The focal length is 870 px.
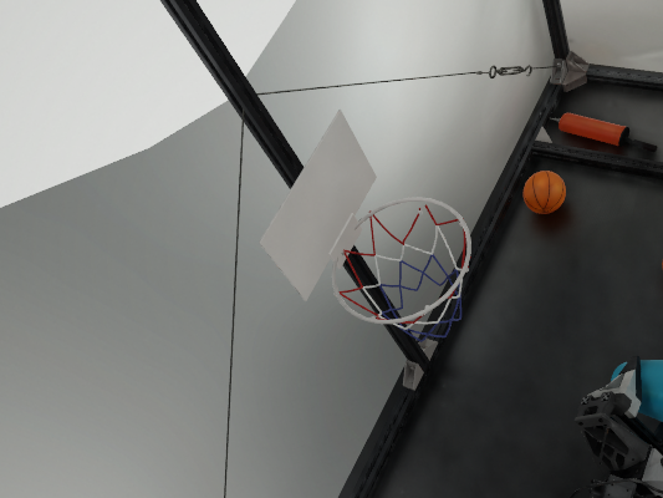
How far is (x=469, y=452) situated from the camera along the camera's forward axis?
1212 millimetres

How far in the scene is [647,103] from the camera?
1420 mm

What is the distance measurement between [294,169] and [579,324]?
1.840 feet

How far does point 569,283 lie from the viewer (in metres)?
1.297

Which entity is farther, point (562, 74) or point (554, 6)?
point (562, 74)

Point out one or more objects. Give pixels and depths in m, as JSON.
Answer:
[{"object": "ball pump", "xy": [601, 128], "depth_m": 1.393}]

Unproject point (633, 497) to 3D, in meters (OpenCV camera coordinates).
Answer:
(0.316, 0.259, 0.904)

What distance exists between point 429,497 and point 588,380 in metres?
0.275

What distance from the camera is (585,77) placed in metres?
1.479

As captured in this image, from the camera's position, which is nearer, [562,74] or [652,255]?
[652,255]

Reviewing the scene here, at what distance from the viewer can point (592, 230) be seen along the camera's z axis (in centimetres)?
133.0

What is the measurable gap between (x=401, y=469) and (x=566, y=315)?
1.082ft

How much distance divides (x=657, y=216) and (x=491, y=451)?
1.436 ft

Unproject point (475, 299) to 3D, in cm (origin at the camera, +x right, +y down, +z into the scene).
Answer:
(22.3, 7.8, 134.0)

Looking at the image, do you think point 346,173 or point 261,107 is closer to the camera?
point 261,107

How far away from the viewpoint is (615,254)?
4.248ft

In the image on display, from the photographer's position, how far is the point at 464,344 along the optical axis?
51.41 inches

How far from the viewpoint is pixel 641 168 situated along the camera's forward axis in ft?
4.377
